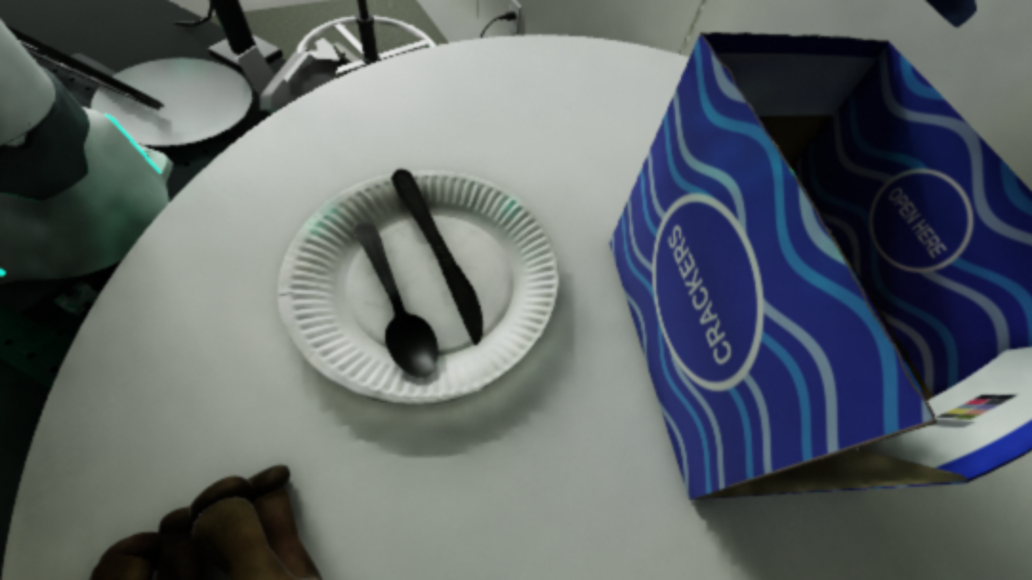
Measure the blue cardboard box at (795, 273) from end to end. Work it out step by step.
Actual size ~ 25.9 cm
Opposite edges: (660, 126), (981, 476)
Size in pixels = sqrt((981 - 660)**2 + (476 - 126)**2) = 475 px
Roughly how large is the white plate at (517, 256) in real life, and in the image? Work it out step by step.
Actual size ~ 22.1 cm
Opposite edges: (278, 289), (558, 289)
Size in pixels = 558 - 278 = 280 px
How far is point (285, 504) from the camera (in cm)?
30.1
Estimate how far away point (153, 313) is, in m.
0.36
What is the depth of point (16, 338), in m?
0.44
